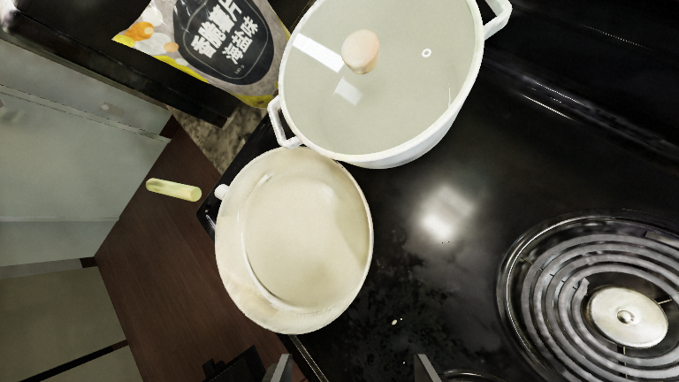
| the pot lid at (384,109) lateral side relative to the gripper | right |
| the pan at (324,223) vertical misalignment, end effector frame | 0.092 m up |
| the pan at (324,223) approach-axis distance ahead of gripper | 0.210 m |
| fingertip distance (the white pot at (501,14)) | 0.354 m |
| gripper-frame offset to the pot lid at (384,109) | 0.041 m to the right, 0.225 m up, 0.068 m forward |
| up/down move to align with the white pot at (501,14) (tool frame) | 0.314 m up |
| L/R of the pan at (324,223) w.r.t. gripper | left |
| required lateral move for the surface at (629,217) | right |
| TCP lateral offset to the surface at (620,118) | 0.322 m to the right |
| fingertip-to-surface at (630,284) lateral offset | 0.346 m to the right |
